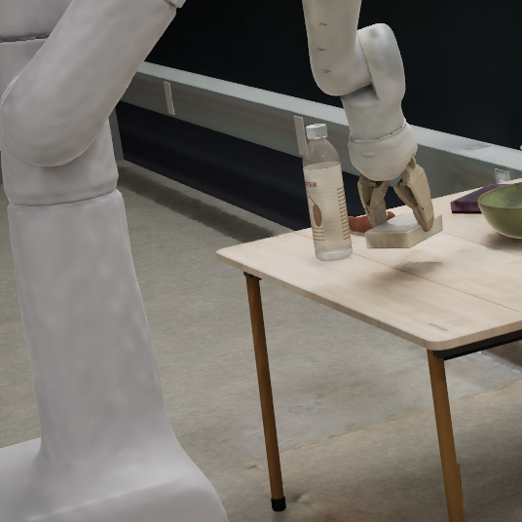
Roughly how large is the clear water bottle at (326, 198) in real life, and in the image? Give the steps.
True size: about 19.0 cm
Endpoints: (317, 137), (335, 259)
Size in pixels = sqrt((335 - 317)^2 + (259 - 137)^2) = 123 px
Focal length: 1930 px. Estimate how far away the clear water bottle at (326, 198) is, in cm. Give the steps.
Depth = focal length * true size / size in pixels = 1930 * 19.0 / 123 = 298.1 cm
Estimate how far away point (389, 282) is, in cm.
278.7
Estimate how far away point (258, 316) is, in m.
3.136
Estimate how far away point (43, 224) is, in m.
2.566
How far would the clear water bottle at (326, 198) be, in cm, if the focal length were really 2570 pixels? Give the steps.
Depth = focal length * true size / size in pixels = 2570 * 19.0 / 123 = 397.0 cm
